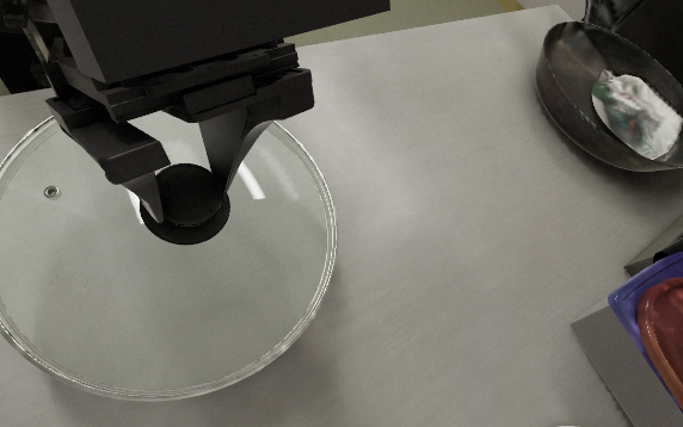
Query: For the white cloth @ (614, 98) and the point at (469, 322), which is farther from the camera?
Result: white cloth @ (614, 98)
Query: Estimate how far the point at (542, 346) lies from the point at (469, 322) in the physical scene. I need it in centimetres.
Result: 8.9
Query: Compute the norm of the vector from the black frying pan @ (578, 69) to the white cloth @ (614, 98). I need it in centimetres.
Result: 8.3
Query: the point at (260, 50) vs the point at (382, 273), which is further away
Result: point at (382, 273)
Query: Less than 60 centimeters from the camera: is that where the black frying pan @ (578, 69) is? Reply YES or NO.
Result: NO
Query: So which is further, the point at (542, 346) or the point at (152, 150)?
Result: point at (542, 346)
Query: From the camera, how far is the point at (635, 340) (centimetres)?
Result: 35.6
